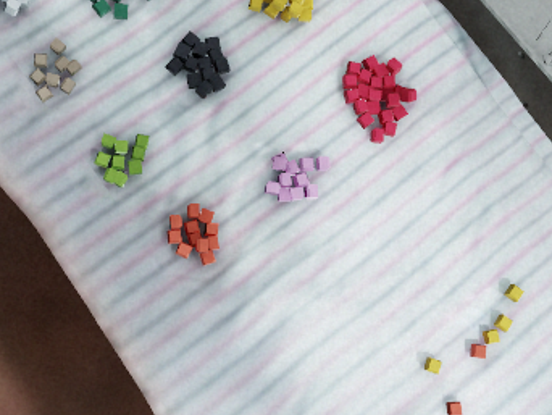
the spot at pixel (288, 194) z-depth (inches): 29.4
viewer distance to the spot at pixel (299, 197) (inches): 29.4
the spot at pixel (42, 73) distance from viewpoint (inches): 28.7
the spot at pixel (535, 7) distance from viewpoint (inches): 41.4
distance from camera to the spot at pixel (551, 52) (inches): 41.2
